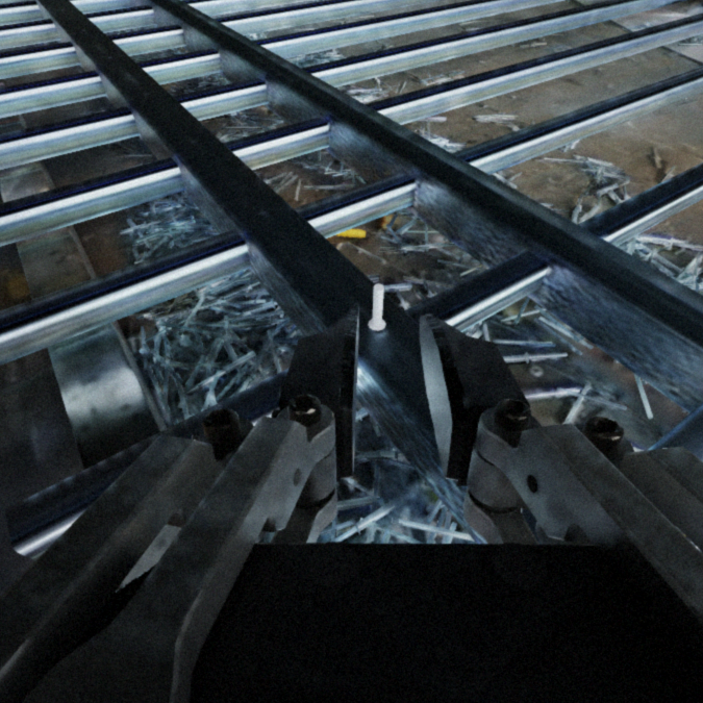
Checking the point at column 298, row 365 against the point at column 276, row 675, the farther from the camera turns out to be the point at column 298, row 365.
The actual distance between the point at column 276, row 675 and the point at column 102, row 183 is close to 38.0 cm.
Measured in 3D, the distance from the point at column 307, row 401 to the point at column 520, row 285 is 21.8 cm.
